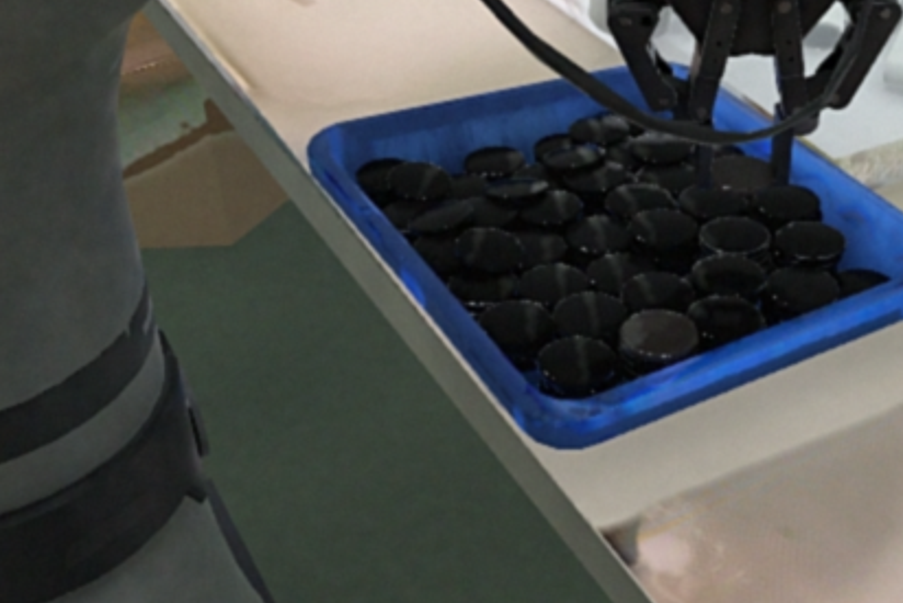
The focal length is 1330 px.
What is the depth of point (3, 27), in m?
0.25
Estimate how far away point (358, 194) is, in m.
0.72
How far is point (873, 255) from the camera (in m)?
0.70
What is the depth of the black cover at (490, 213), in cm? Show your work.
Real size ≈ 2.4 cm
Edges: (473, 213), (517, 213)
Size in pixels = 517 − 473 = 44 px
Depth = focal length × real size ÷ size in pixels = 1330 × 2.4 ÷ 44 = 72.5 cm
